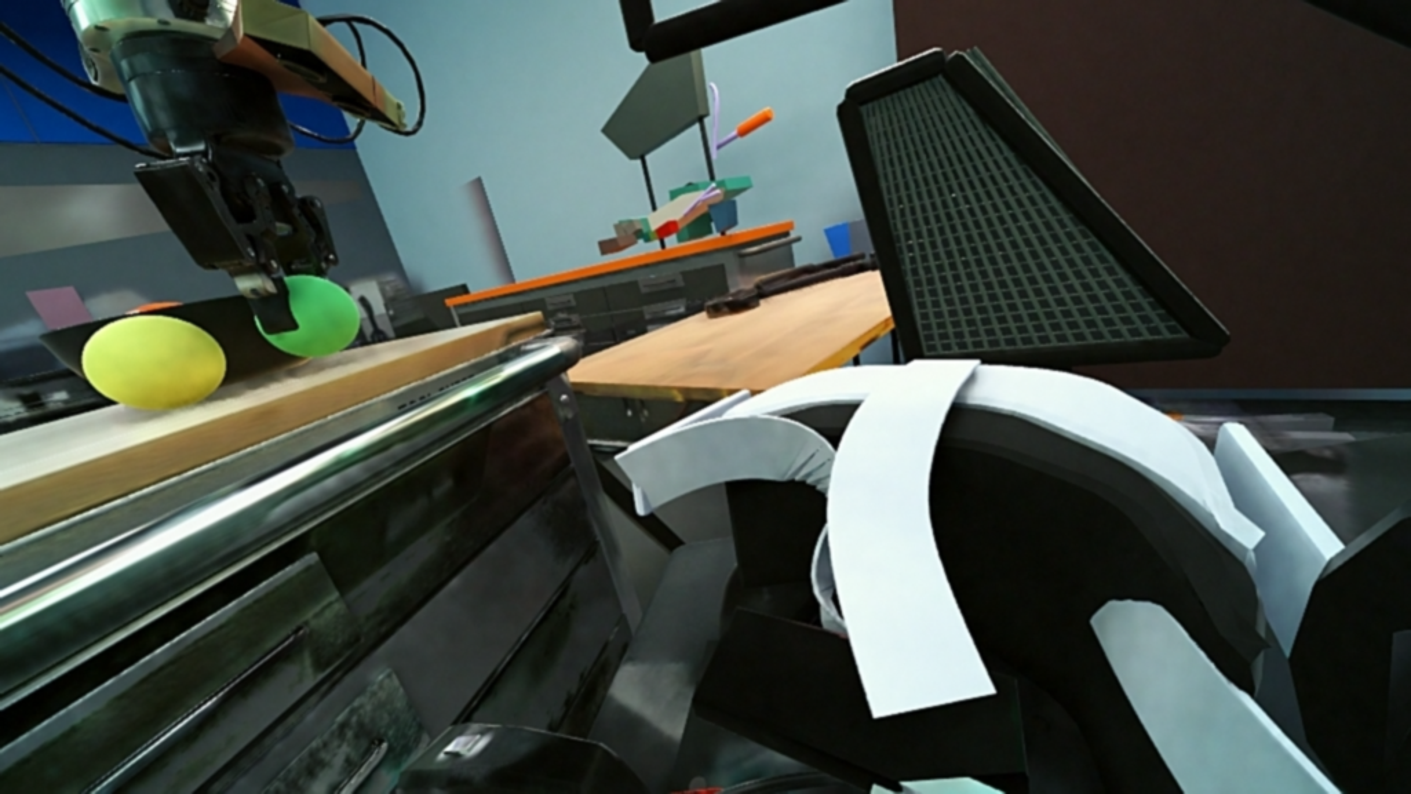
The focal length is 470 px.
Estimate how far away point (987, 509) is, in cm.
15.0
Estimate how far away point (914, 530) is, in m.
0.13
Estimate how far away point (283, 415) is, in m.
0.24
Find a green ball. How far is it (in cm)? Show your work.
Location: (328, 317)
Edges: (286, 351), (336, 285)
Size in pixels = sqrt((336 - 286)^2 + (351 - 285)^2) = 83 px
Real size: about 5.8 cm
Distance = focal length * real size / size in pixels = 470 * 5.8 / 83 = 32.8 cm
